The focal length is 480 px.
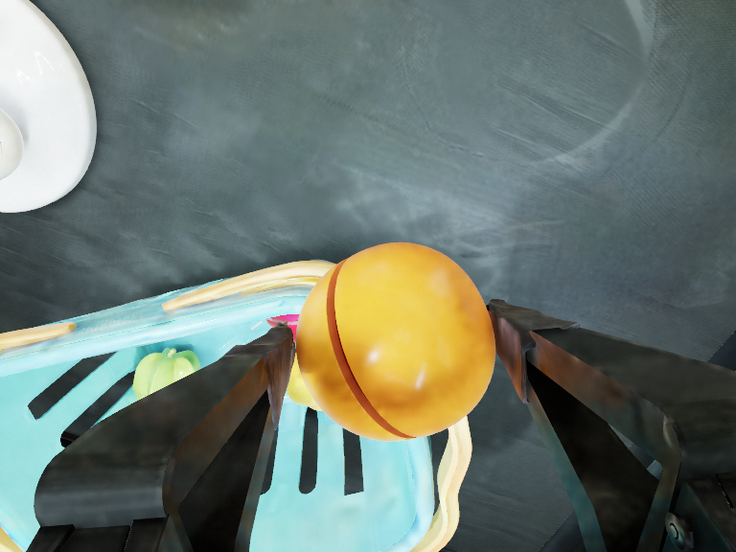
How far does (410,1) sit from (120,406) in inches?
13.00

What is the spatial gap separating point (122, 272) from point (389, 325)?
289 millimetres

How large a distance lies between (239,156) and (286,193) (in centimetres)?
3.7

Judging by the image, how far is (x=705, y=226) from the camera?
1.030ft

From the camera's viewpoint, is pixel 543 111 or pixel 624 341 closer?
pixel 624 341

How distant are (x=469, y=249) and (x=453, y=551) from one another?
311mm

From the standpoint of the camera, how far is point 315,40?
0.275 metres

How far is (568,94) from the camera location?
28.3 centimetres

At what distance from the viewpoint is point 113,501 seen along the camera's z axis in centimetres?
7.2

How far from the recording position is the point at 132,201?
32.0 centimetres

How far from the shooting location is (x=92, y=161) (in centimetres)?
30.9

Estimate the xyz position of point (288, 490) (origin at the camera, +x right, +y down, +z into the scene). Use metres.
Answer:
(-0.053, 0.143, 0.319)

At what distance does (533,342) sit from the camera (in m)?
0.119

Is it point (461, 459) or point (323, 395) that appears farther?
point (461, 459)

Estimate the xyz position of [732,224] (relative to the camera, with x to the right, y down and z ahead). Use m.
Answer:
(0.239, -0.034, 0.313)

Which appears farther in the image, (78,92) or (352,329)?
(78,92)

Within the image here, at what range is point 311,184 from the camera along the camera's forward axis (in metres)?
0.311
